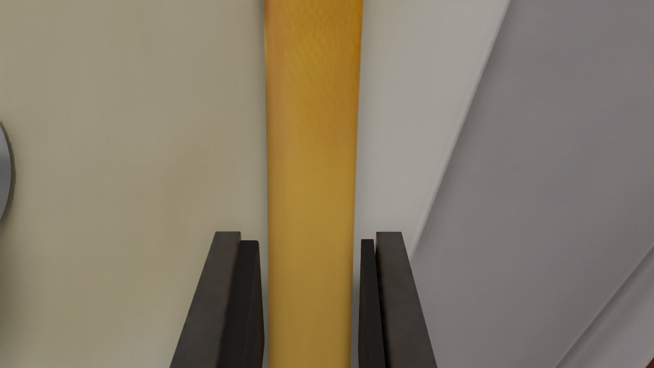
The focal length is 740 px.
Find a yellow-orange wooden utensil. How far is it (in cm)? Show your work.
Position in the image: (300, 262)
Edge pixels: (266, 184), (355, 184)
Apparent span = 355 - 266 = 89 px
Real span ≈ 1.5 cm
Depth = focal length × real span / apparent span = 740 × 1.5 / 89 = 12.5 cm
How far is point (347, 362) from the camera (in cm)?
12.5
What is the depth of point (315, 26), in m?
0.127
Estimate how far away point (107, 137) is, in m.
0.164
